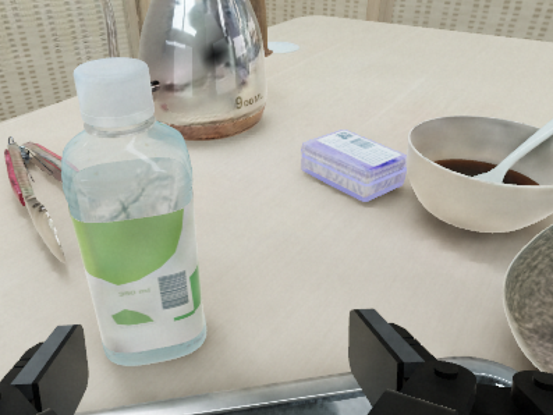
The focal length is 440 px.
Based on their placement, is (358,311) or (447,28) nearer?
(358,311)

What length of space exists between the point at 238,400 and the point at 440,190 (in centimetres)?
20.7

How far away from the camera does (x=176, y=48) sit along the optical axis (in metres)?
0.43

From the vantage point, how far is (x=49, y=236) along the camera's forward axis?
279 mm

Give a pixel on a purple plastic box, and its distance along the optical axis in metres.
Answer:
(348, 163), 0.379 metres

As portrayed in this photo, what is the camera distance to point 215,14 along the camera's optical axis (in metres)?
0.42

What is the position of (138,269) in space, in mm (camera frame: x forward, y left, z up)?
(199, 65, -29)

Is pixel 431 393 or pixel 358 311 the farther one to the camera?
pixel 358 311

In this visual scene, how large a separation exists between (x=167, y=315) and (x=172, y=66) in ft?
0.96

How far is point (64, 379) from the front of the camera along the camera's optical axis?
4.45 inches

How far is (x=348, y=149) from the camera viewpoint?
0.40 metres

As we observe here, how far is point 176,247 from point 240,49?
11.74 inches

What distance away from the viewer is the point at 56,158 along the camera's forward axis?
388 mm

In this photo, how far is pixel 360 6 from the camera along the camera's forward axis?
1263 millimetres

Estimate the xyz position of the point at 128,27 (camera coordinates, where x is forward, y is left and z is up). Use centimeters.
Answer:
(100.2, 34.1, 41.0)

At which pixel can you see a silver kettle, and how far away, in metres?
[188,43], 0.424 metres

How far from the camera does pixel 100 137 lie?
0.18 m

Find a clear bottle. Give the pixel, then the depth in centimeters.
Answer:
[162, 316], 21.5 centimeters

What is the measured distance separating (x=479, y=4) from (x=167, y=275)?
1.19m

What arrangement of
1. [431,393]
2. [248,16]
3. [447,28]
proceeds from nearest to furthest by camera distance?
[431,393] < [248,16] < [447,28]
